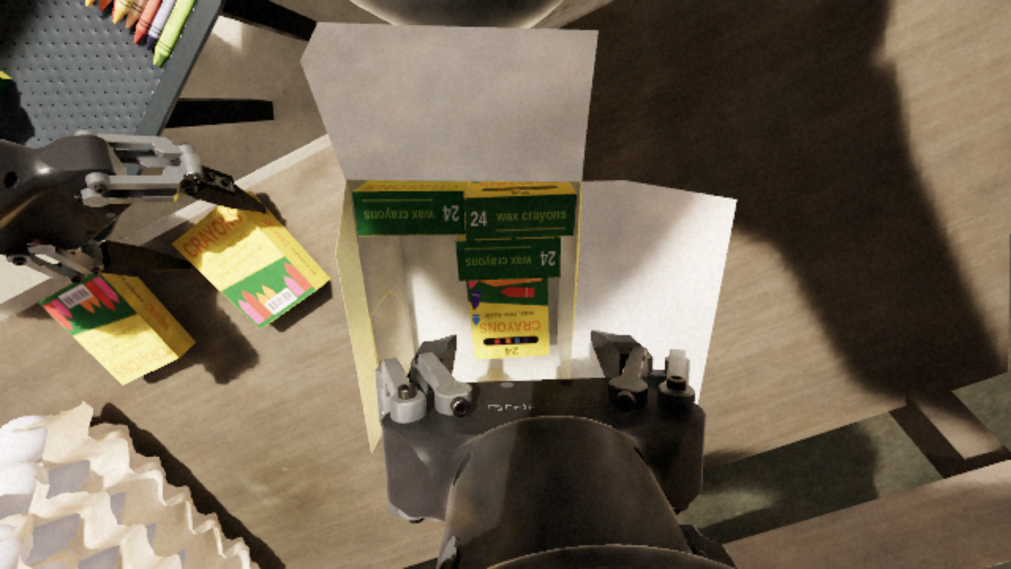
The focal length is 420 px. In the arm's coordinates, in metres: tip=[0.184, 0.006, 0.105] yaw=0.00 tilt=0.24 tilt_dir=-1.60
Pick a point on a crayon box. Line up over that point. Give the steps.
Crayon box: pixel (248, 266)
Going straight down, the gripper lands at: (516, 262)
Offset right in the picture ≈ -0.221 m
Offset up in the picture ≈ 0.004 m
Picture right, in the arm's axes = (cos(yaw), sin(yaw)) = (cos(0.00), sin(0.00)) = (1.000, 0.000)
Picture up, in the arm's axes = (-sin(yaw), cos(yaw)) = (0.000, 1.000)
Move = offset right × picture right + offset up × picture up = -0.221 × (1.000, 0.000) + 0.004 × (0.000, 1.000) = (-0.221, 0.004) m
New position = tip + move = (0.184, 0.006) + (-0.221, 0.004) = (-0.037, 0.010) m
Distance to move = √((-0.221)² + 0.004²) = 0.221 m
Already lined up (within 0.02 m)? 0.221 ≥ 0.02, so no
